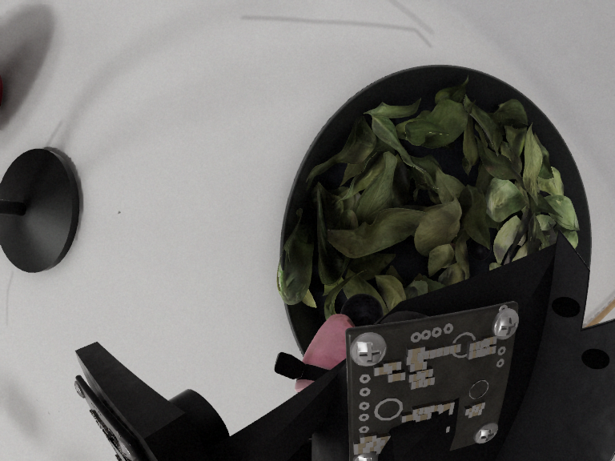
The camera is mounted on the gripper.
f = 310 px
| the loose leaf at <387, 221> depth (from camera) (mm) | 166 |
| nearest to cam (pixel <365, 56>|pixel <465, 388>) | pixel <465, 388> |
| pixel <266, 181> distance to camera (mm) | 174 |
